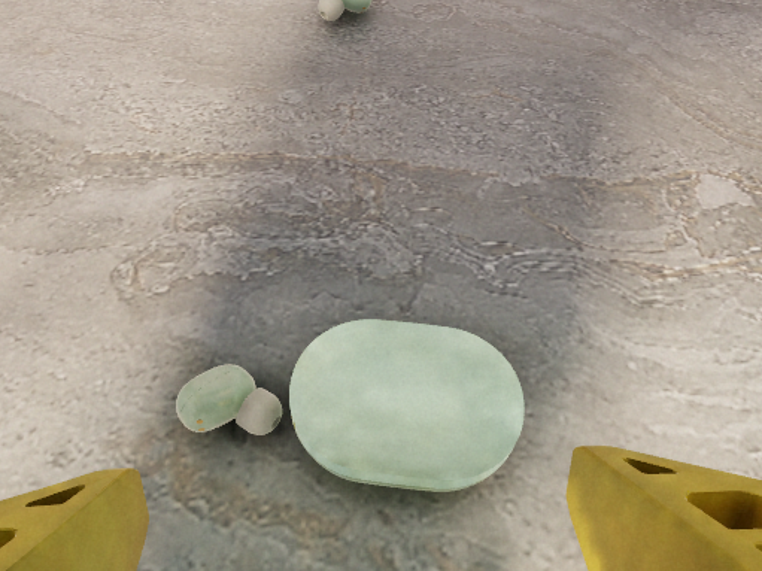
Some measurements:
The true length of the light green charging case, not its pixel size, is 0.058 metres.
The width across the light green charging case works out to 0.041 metres.
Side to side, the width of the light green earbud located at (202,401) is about 0.016 metres.
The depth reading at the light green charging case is 0.127 metres.
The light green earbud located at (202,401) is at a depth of 0.135 metres.
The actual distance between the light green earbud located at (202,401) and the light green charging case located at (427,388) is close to 0.059 metres.
